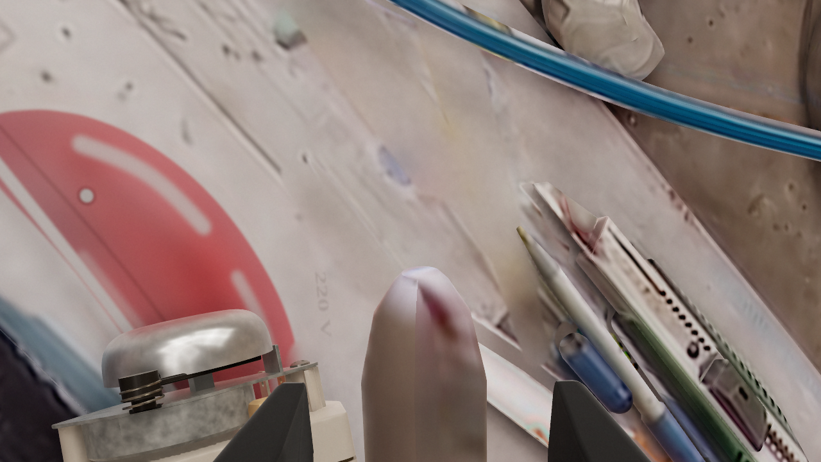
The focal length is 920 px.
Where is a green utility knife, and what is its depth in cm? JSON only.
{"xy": [657, 323], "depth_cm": 32.8}
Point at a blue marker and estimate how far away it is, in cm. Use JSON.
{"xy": [606, 375], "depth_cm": 31.5}
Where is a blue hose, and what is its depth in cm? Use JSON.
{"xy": [591, 76], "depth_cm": 30.6}
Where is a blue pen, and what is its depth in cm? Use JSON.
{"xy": [662, 432], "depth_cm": 33.0}
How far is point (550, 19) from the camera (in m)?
0.33
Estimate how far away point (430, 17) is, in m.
0.29
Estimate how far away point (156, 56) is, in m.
0.27
